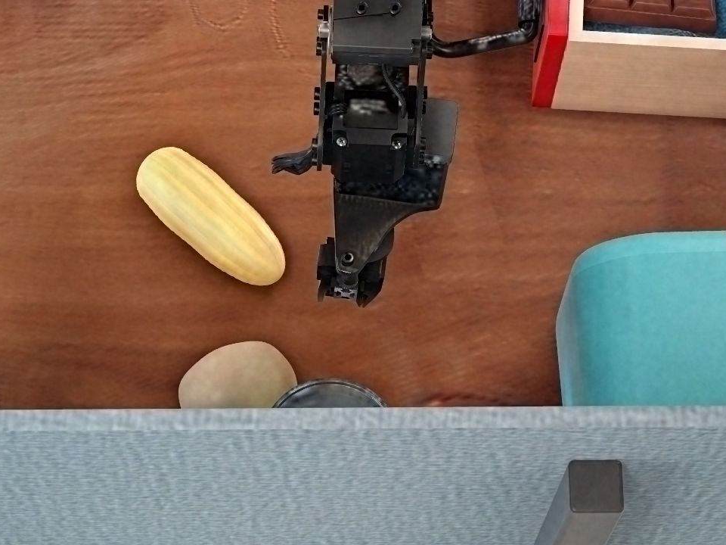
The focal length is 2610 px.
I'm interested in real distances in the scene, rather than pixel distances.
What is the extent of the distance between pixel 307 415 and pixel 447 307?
1.052ft

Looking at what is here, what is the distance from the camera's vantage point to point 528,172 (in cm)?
130.0

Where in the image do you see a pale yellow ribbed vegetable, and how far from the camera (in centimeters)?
(239, 255), 125.1 centimeters

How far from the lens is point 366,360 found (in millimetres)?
1266

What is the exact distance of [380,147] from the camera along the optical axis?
40.77 inches

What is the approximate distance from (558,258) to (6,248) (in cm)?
27.1

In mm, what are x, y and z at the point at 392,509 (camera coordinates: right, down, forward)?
(12, 98, 1084)

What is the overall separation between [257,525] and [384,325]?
191 mm

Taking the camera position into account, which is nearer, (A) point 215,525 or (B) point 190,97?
(A) point 215,525

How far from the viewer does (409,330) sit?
4.173 feet

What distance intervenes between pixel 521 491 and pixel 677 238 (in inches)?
5.80

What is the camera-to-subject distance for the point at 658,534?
1134 millimetres

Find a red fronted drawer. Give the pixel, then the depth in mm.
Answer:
[590,70], 1262 mm

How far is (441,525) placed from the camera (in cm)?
111.3

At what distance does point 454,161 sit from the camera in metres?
1.30

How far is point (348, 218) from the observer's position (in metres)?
1.11

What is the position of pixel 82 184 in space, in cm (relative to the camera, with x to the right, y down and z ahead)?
(-13.9, -4.3, 129.0)

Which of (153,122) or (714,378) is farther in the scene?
(153,122)

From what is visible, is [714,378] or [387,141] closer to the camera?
[387,141]
